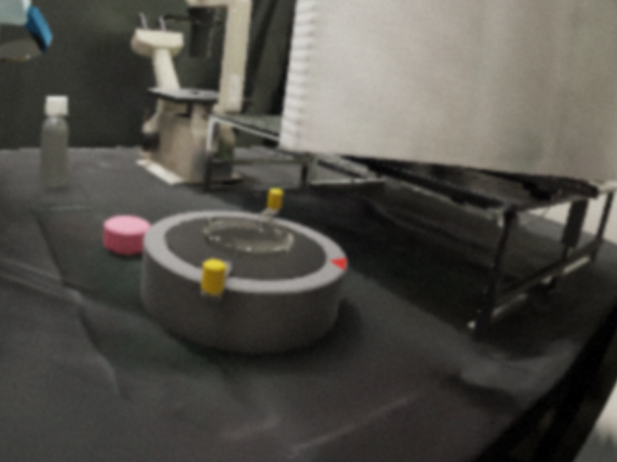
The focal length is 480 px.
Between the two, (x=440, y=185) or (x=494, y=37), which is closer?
(x=494, y=37)

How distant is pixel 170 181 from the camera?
0.904 metres

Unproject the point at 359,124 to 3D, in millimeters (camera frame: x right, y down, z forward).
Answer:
(31, -63, 276)

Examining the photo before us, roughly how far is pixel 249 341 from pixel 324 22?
0.925 feet

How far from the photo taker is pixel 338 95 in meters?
0.266

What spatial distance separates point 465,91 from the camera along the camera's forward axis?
0.292 meters

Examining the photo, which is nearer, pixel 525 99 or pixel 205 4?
pixel 525 99

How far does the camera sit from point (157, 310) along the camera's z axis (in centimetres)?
43.7

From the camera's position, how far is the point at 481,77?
29.1 centimetres

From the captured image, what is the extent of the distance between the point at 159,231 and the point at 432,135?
0.312m

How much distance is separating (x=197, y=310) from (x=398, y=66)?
0.875 feet

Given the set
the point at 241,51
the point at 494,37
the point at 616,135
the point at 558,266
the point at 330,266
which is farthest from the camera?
the point at 241,51

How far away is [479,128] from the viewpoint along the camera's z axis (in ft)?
0.994

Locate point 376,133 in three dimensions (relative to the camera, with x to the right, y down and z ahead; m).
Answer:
(0.042, -0.058, 0.282)

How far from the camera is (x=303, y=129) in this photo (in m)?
0.271

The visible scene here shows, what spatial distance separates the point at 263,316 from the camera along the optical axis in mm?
413

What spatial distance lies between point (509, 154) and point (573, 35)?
114 millimetres
